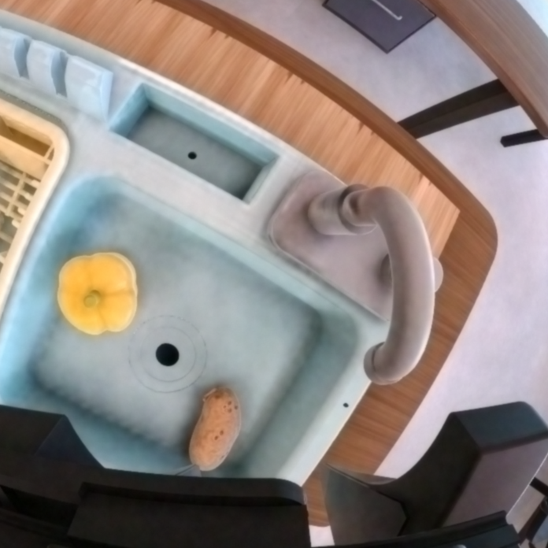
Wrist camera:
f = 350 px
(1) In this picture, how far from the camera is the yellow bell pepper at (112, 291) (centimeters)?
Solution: I'd say 18.1 centimeters.
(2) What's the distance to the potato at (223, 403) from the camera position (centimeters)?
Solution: Somewhere near 22.9 centimeters.
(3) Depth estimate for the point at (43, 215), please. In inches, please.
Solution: Its depth is about 6.5 inches.
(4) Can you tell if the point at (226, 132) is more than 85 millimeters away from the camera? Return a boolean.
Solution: True
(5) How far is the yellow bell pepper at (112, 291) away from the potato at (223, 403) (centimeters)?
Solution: Just about 10.9 centimeters.
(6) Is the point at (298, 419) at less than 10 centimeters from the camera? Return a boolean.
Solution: False
